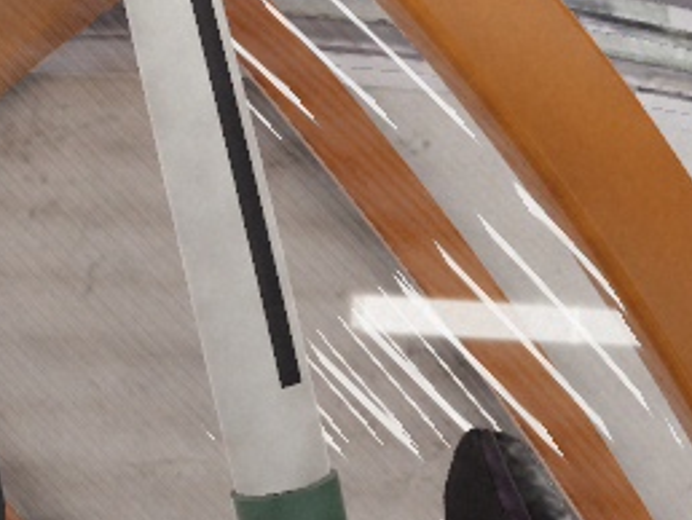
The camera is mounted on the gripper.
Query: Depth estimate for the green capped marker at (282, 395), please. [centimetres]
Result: About 8.7 centimetres from the camera.
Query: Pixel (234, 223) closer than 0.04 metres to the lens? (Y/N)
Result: N
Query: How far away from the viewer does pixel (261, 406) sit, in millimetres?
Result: Somewhere near 86 millimetres.
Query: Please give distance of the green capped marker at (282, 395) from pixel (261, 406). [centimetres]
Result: About 0.3 centimetres.
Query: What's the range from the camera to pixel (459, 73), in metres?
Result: It's roughly 0.102 metres from the lens.
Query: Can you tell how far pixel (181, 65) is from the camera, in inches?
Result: The depth is 3.4 inches.
